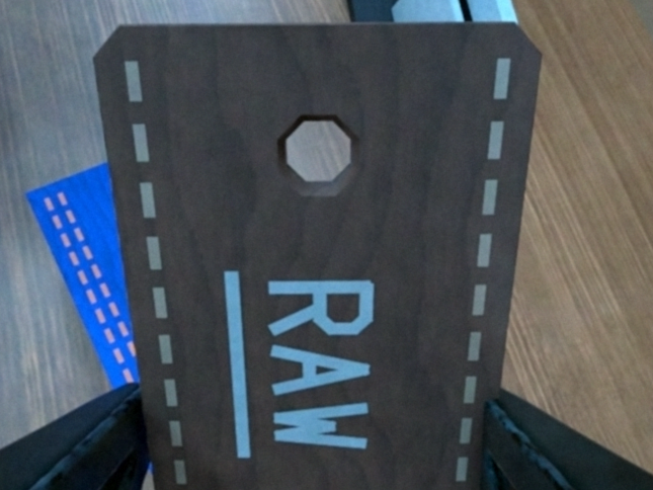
depth to the spot at [386, 247] = 7.3 cm.
farther target (the spot at [141, 315], the spot at [88, 360]) = The spot at [88, 360].
depth of the spot at [566, 369] = 27.8 cm.
point-to-point distance the spot at [386, 247]–the spot at [566, 369] = 24.7 cm.
